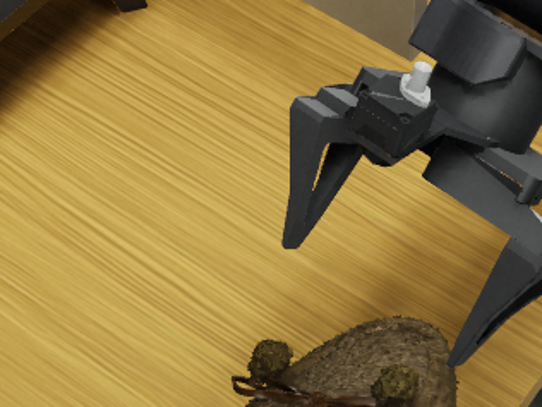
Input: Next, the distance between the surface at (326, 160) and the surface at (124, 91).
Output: 37 centimeters
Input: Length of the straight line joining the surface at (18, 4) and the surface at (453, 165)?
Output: 40 centimeters
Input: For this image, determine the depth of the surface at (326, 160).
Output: 76 centimeters
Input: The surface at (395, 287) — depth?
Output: 99 centimeters
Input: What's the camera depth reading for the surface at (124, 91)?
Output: 109 centimeters
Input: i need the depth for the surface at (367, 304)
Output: 98 centimeters
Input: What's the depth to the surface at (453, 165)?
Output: 67 centimeters
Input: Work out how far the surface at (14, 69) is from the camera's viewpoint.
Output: 111 centimeters
